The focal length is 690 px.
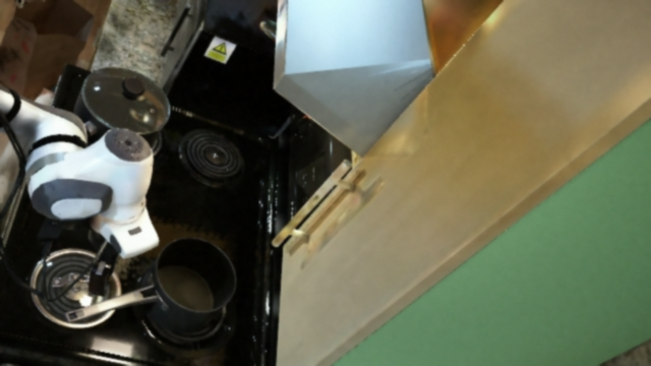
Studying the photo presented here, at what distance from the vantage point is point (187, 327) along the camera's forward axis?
142.2 centimetres

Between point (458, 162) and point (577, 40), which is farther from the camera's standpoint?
point (458, 162)

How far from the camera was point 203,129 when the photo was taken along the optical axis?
1838 millimetres

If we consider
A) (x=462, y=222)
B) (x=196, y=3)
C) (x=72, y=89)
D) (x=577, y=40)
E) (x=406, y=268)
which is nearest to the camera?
(x=577, y=40)

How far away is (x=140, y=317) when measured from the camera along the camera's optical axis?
56.32 inches

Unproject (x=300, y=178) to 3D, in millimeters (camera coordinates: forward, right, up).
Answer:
(1637, -59, 11)

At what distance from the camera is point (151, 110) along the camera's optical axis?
1.62 metres

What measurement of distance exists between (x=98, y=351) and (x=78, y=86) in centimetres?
69.4

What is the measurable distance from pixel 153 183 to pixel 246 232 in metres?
0.26

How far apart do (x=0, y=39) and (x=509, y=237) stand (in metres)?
2.76

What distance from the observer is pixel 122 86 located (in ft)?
5.16

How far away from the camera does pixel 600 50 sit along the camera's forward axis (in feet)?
1.79

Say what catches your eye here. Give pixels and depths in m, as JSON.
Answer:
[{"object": "glass lid", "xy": [146, 114], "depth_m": 1.605}, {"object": "dark saucepan", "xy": [190, 262], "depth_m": 1.534}, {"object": "stove burner coil", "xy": [176, 339], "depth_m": 1.436}, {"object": "cabinet door", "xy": [514, 95], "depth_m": 0.632}]

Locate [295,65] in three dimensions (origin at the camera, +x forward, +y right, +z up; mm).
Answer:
(863, -38, 147)

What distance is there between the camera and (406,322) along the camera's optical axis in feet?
2.41

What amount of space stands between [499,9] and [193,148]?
1.18 metres

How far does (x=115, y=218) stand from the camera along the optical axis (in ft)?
3.53

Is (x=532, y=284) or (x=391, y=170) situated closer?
(x=532, y=284)
